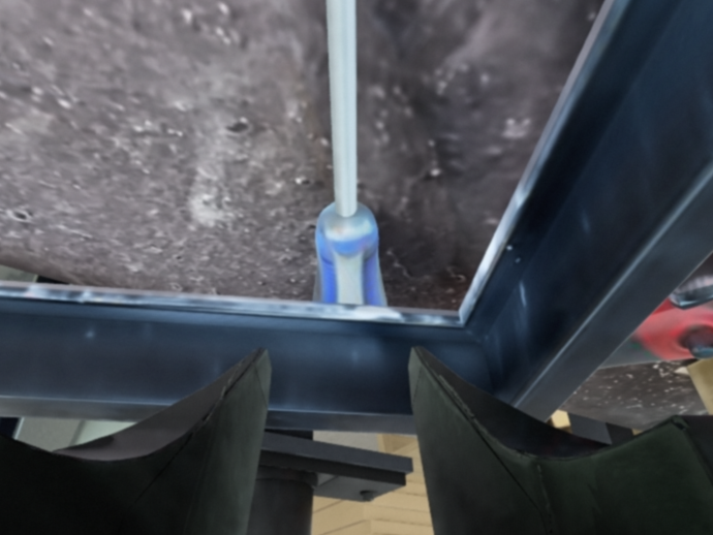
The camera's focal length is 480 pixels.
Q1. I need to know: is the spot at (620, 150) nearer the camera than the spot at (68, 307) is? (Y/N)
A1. Y.

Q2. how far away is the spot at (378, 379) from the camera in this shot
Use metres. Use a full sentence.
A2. The camera sees the spot at (378, 379) at a depth of 0.173 m.

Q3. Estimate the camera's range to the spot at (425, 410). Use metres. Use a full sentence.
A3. Measured from the camera, the spot at (425, 410) is 0.124 m away.

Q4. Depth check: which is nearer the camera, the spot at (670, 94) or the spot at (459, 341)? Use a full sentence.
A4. Checking the spot at (670, 94) against the spot at (459, 341), the one with less depth is the spot at (670, 94).

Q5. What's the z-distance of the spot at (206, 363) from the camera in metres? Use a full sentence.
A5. The distance between the lens and the spot at (206, 363) is 0.168 m.

